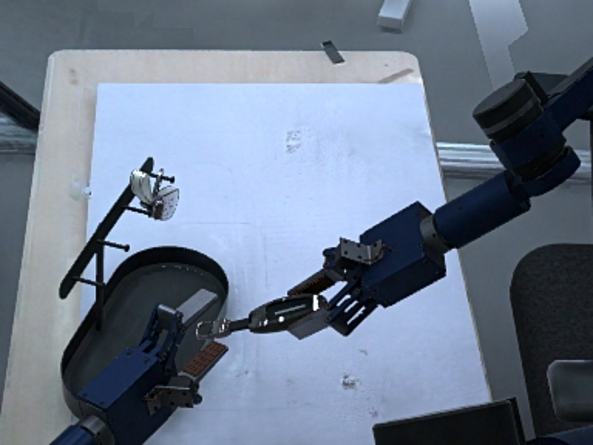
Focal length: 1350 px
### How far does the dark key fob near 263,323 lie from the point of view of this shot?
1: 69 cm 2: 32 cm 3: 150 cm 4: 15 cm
3: 150 cm

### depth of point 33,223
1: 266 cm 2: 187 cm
2: 187 cm

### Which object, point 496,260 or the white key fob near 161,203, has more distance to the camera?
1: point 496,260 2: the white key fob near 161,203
1: point 496,260

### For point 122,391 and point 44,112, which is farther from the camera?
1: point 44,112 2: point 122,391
1: point 44,112

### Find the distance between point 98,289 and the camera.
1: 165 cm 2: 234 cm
1: 165 cm

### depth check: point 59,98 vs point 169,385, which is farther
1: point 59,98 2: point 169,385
1: point 59,98

